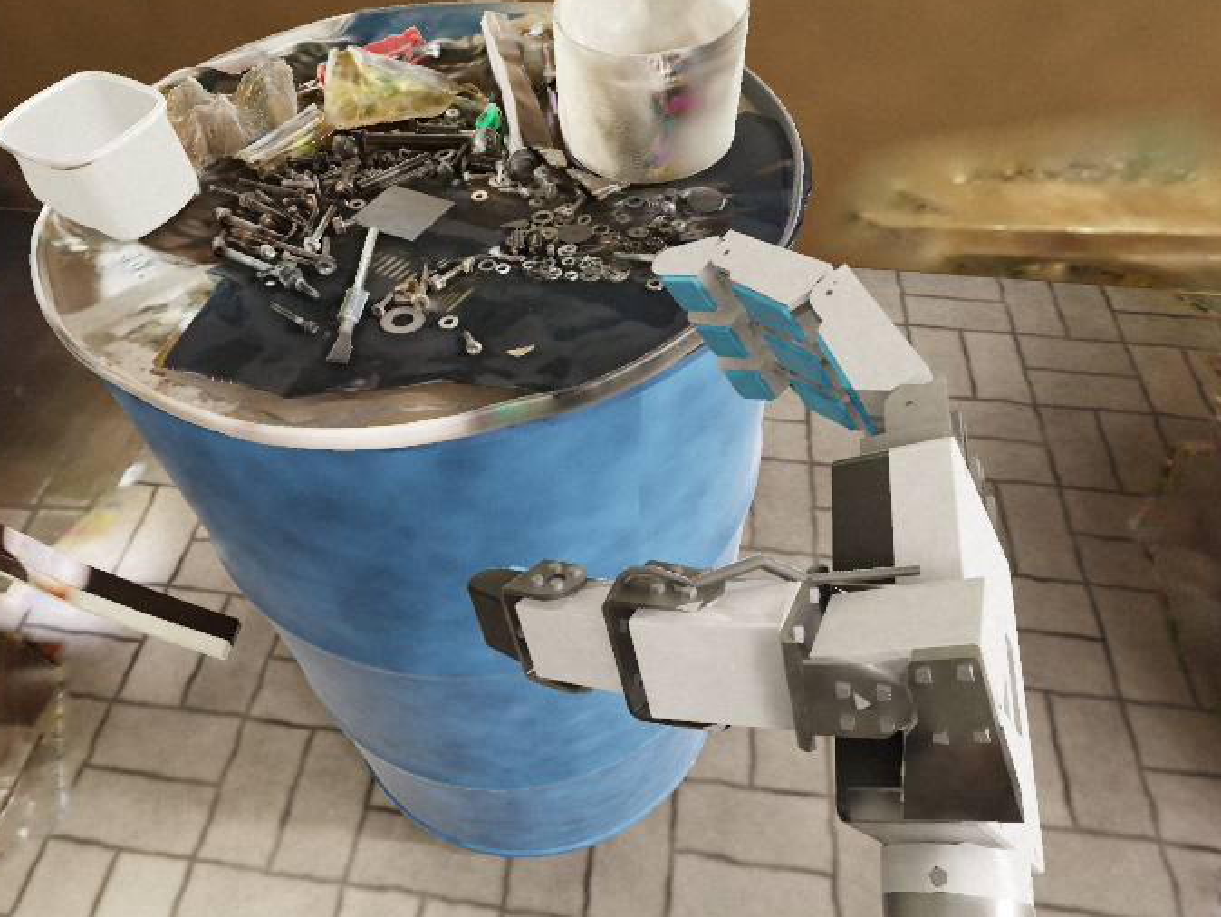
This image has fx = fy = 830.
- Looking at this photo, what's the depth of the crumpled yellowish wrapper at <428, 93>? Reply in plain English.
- The crumpled yellowish wrapper at <428, 93> has a depth from the camera of 70.4 cm.
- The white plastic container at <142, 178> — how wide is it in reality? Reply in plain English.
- The estimated width of the white plastic container at <142, 178> is 11.5 cm.
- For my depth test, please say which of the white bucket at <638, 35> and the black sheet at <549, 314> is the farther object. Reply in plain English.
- Looking at the white bucket at <638, 35> and the black sheet at <549, 314>, the one further back is the white bucket.
